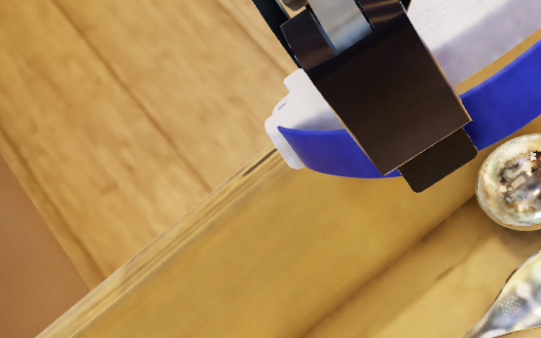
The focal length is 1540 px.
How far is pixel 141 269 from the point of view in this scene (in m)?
0.560

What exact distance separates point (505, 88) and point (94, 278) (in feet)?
3.716

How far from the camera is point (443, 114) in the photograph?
0.378 m

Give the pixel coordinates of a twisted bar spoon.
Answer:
(531, 289)

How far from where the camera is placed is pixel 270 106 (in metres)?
1.561

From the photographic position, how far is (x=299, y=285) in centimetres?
60.3

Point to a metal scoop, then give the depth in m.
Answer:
(510, 193), 0.611 m

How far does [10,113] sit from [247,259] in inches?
46.76

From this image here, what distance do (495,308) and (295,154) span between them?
148 mm

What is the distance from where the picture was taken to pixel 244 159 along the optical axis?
1536 mm

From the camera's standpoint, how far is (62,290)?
1232 millimetres

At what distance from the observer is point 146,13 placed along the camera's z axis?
172.4 centimetres

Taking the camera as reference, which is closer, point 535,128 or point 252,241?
point 252,241

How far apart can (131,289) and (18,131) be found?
117.2cm

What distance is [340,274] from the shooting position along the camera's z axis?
2.005ft

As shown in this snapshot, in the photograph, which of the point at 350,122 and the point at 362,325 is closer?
the point at 350,122

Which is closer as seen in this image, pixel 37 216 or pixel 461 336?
pixel 461 336

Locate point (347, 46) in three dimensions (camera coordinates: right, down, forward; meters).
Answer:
(0.017, -0.028, 0.346)

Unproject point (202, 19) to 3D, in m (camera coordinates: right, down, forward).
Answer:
(-0.074, -0.162, 1.678)
